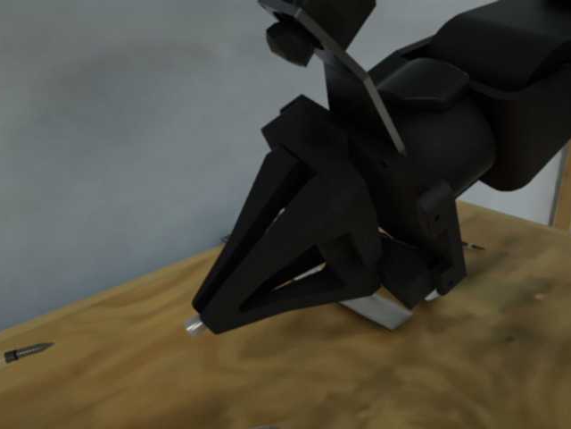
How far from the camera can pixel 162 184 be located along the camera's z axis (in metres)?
0.35

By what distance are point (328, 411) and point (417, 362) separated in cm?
6.2

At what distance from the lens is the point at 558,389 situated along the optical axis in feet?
0.79

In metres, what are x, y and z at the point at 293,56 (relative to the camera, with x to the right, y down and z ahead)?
(0.002, -0.052, 0.154)

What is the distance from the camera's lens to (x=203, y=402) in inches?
9.48

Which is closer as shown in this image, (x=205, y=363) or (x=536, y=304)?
(x=205, y=363)

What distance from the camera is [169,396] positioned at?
0.805ft

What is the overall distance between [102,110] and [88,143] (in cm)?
2.3

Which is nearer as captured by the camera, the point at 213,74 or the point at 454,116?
the point at 454,116

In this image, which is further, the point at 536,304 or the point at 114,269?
the point at 114,269

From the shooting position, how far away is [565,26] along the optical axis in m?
0.21

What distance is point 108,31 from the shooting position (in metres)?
0.29

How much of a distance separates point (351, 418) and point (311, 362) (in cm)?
4.4

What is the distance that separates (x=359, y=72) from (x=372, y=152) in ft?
0.11

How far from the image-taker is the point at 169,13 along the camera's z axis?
12.40 inches

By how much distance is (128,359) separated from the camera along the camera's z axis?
27.2 centimetres

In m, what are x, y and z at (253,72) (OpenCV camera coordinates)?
(-0.025, -0.113, 0.374)
